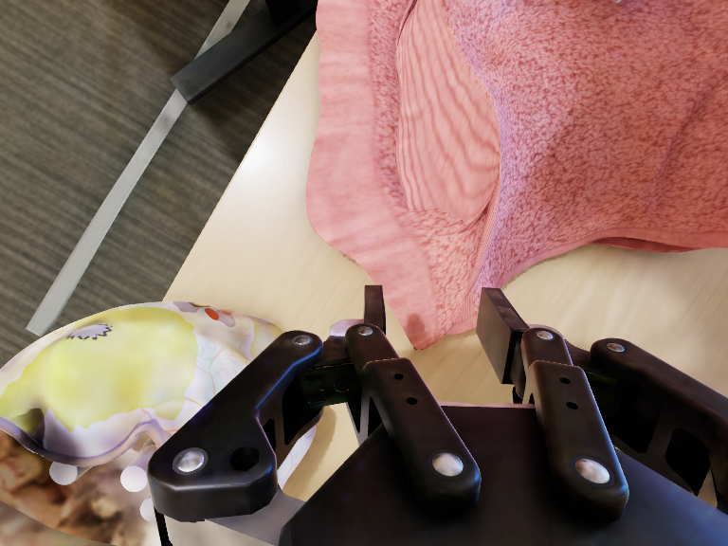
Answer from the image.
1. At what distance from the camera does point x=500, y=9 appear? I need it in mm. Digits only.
271
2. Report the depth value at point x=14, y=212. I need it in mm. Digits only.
1025
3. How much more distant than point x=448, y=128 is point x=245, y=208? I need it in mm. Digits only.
46
